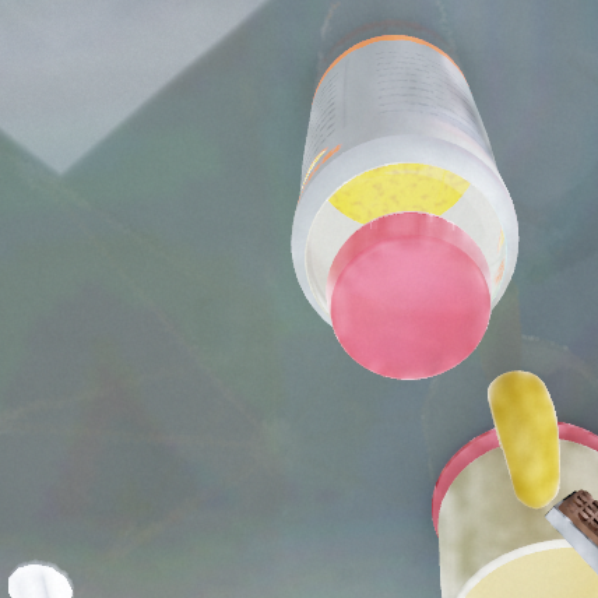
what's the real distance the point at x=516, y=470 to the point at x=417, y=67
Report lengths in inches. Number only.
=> 5.8
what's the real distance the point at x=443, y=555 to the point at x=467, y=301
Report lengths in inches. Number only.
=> 8.7
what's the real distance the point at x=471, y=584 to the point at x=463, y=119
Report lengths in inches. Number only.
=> 7.1
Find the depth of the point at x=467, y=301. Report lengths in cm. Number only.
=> 25.2
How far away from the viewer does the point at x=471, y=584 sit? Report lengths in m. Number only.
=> 0.402
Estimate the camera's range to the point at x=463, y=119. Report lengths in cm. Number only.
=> 31.4
